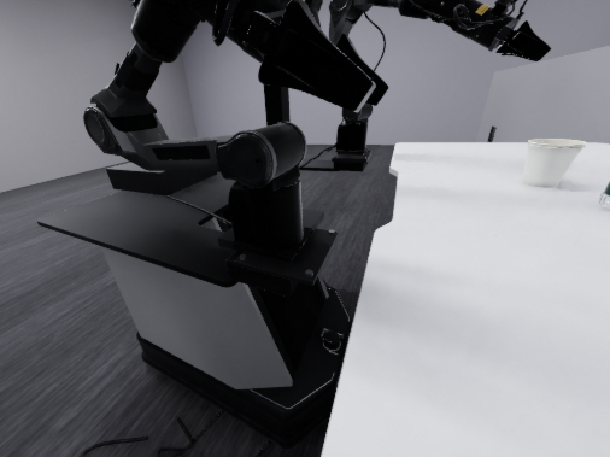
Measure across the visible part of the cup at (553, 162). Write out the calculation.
Actual span ≈ 8.4 cm
Edge pixels: (552, 188), (554, 147)
Apparent span = √((554 - 552)² + (188 - 147)²) = 41 px
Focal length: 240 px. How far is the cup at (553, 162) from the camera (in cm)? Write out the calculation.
Distance = focal length · actual span / apparent span = 240 · 8.4 / 41 = 49.2 cm
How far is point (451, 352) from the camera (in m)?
0.199
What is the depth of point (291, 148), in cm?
27.9
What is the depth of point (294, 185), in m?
0.290
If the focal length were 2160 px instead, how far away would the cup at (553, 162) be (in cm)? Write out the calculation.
Distance = focal length · actual span / apparent span = 2160 · 8.4 / 41 = 442.5 cm
